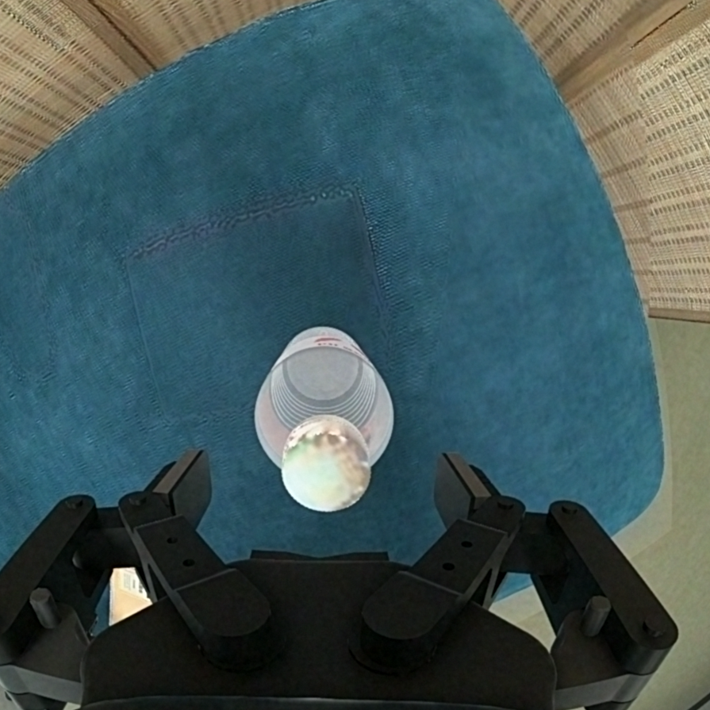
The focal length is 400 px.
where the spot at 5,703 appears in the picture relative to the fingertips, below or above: Below.
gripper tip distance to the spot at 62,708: 43.2 centimetres.
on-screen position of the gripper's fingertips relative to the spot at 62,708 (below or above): Above.
